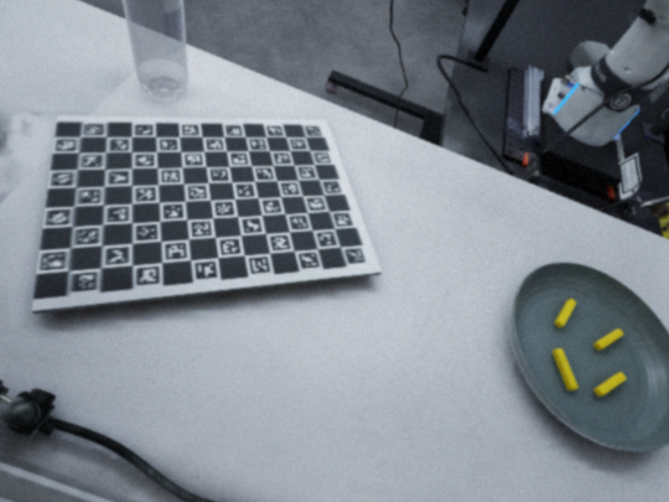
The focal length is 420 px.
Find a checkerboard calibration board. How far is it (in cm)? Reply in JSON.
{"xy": [294, 202], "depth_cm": 56.5}
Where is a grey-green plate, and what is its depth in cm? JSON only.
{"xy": [655, 384], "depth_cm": 56.3}
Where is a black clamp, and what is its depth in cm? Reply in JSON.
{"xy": [21, 409], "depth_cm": 35.3}
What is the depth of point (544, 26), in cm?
127.8
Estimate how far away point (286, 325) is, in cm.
49.3
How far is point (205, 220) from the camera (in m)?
0.517
